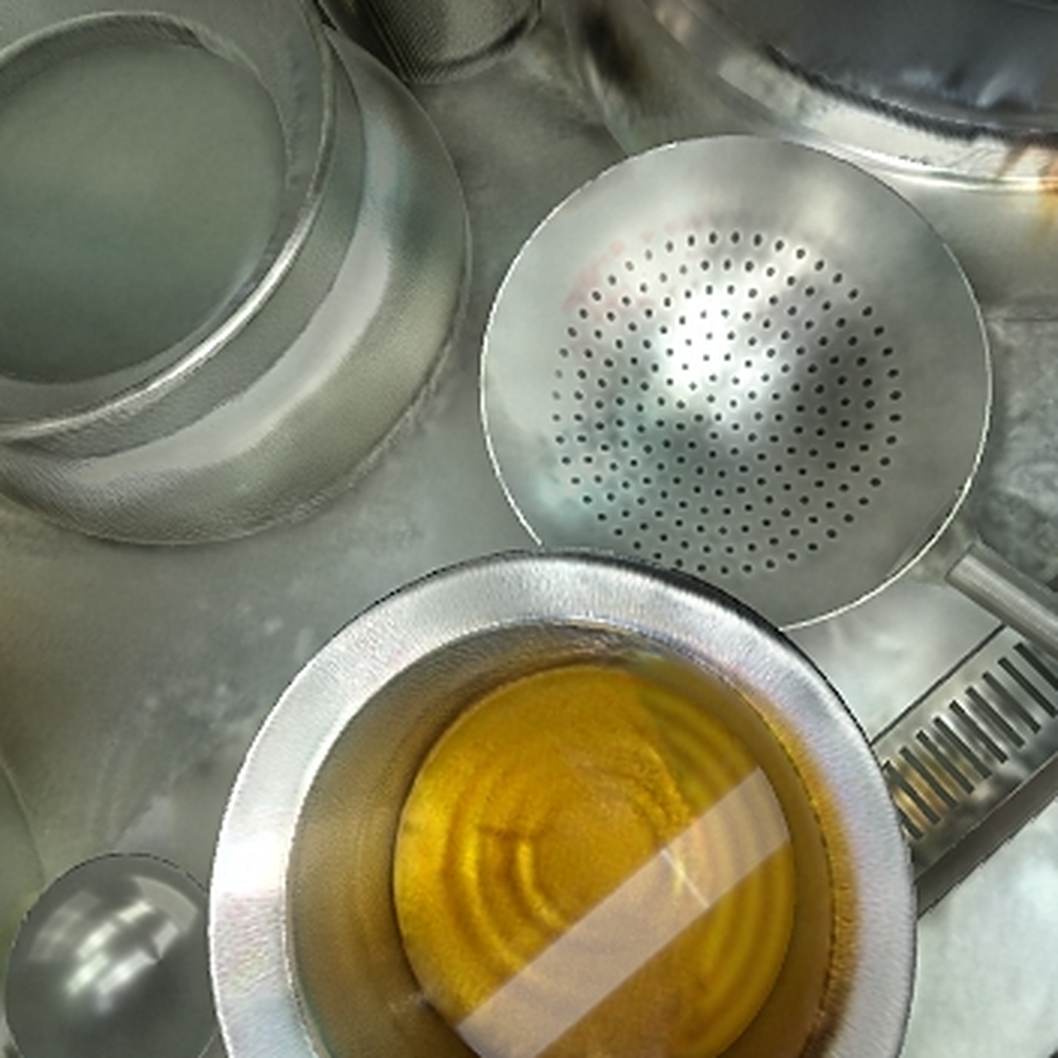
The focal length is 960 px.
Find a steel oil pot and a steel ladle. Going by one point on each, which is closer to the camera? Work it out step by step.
Steel oil pot: pixel (686, 1017), depth ~ 46.0 cm
Steel ladle: pixel (109, 990), depth ~ 54.1 cm
Comparison: 46.0 < 54.1
Answer: steel oil pot
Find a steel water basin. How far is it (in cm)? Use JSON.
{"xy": [85, 235], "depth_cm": 56.2}
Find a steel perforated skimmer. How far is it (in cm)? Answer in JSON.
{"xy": [804, 467], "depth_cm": 55.6}
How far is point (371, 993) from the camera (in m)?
0.436
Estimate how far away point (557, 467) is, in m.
0.531
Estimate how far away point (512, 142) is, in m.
0.654
